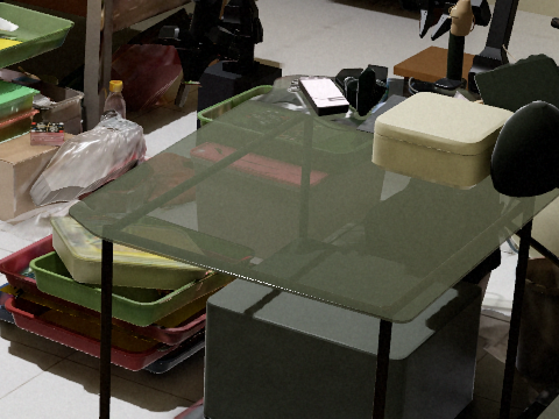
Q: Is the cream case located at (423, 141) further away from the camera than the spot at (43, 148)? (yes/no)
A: no
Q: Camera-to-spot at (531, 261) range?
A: Roughly 3.09 m from the viewpoint.
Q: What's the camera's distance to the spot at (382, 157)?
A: Its depth is about 2.69 m.
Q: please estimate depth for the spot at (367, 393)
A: Depth: 2.68 m.
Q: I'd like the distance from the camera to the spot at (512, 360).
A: Close to 2.76 m.
